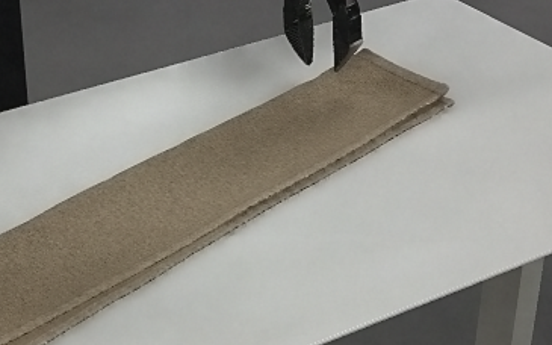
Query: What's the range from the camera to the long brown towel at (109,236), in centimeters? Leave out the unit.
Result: 148
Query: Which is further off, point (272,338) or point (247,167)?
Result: point (247,167)
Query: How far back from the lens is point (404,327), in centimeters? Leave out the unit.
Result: 270
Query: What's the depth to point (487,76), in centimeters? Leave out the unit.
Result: 184
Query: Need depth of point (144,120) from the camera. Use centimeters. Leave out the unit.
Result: 172
